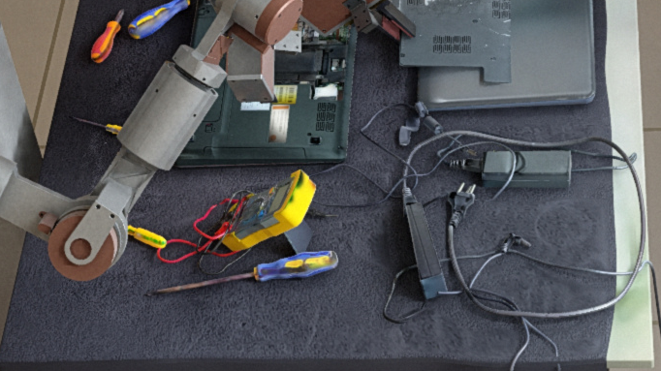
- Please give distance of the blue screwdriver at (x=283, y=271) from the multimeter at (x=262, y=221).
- Straight line: 0.07 m.
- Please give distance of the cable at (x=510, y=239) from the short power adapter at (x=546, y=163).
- Straight line: 0.13 m.
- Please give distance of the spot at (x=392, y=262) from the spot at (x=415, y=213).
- Straight line: 0.07 m.
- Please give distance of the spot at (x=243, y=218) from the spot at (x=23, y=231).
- Straight line: 0.45 m.
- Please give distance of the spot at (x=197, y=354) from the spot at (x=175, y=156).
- Straight line: 0.31 m.
